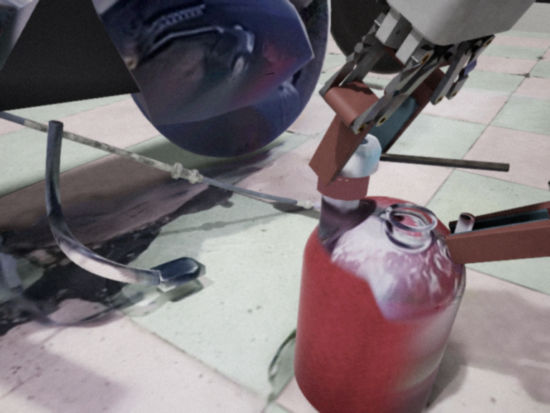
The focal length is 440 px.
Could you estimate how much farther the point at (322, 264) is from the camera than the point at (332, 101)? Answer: approx. 78 mm
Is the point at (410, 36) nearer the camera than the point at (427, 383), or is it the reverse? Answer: the point at (410, 36)
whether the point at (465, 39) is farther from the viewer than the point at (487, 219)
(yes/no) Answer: no
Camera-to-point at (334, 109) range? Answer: approx. 238 mm
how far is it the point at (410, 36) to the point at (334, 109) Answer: approx. 52 mm
